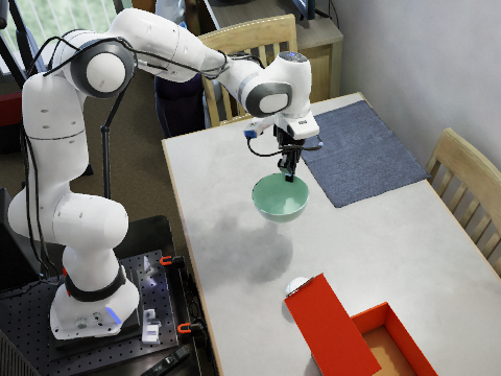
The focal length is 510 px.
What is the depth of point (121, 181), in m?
2.770
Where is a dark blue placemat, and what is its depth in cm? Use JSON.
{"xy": [341, 162], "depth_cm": 165.6}
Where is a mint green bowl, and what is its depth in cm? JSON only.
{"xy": [269, 200], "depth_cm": 140.9}
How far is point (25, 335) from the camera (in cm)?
130.1
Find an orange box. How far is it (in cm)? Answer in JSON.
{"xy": [380, 346], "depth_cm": 121.9}
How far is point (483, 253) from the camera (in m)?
1.434
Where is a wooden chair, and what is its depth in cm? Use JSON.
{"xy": [451, 157], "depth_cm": 151.9}
